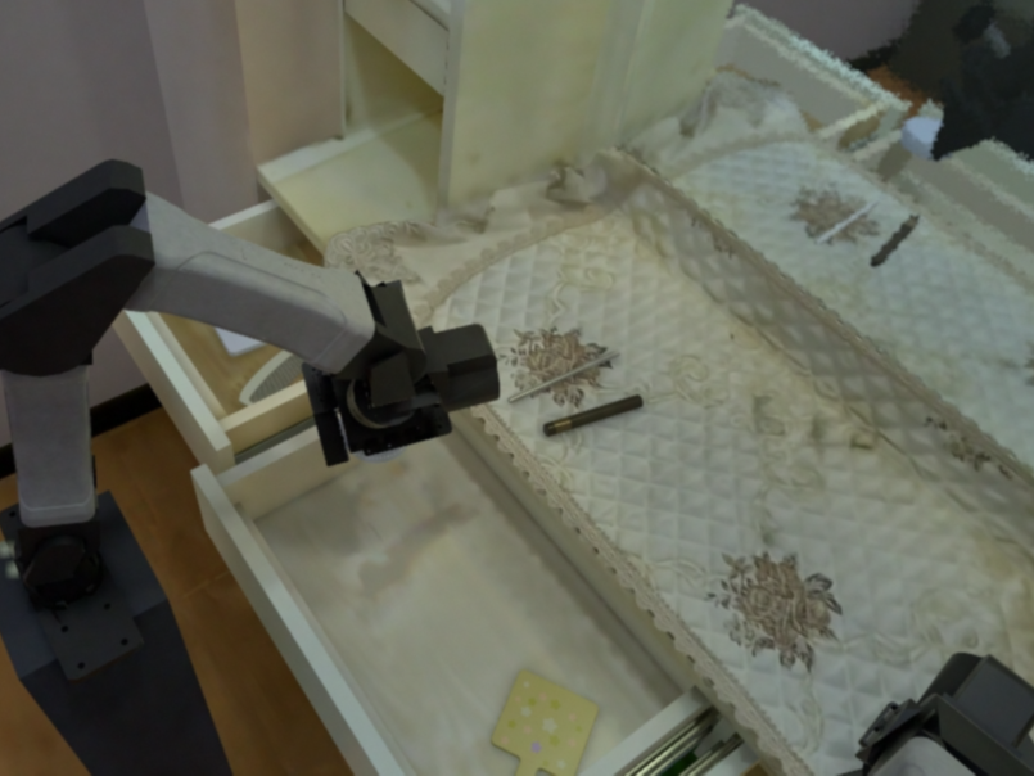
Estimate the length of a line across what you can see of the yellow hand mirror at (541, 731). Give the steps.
Physical size ≈ 8.7 cm
Endpoints: (501, 714), (584, 750)
Size in pixels = √((584 − 501)² + (750 − 714)²) = 90 px
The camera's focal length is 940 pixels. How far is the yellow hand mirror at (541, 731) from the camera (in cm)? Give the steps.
Depth = focal length × physical size ÷ size in pixels = 940 × 8.7 ÷ 90 = 90.9 cm
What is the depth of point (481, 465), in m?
1.140
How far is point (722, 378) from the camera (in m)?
1.060
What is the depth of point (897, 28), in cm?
81.7
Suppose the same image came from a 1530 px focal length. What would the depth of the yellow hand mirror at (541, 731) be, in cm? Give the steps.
Depth = focal length × physical size ÷ size in pixels = 1530 × 8.7 ÷ 90 = 147.9 cm
